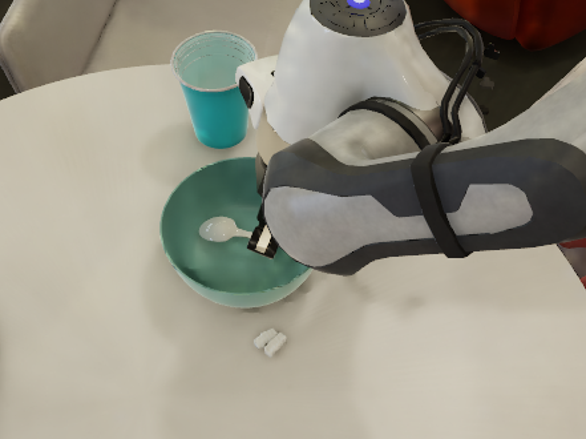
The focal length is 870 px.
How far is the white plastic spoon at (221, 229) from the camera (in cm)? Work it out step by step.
Physical span ≈ 4.7 cm
Edges: (199, 229), (241, 229)
Apparent span = 241 - 199 = 42 px
Depth = focal length · physical span / apparent span = 870 · 4.7 / 42 = 97.4 cm
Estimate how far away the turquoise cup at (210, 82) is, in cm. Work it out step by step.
Physical span ≈ 13.5 cm
Edges: (202, 143), (218, 30)
Apparent span = √((218 - 202)² + (143 - 30)²) = 114 px
Depth = focal length · physical span / apparent span = 870 · 13.5 / 114 = 103.0 cm
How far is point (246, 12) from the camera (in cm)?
159.7
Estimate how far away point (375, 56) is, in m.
0.608
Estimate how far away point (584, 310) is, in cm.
86.5
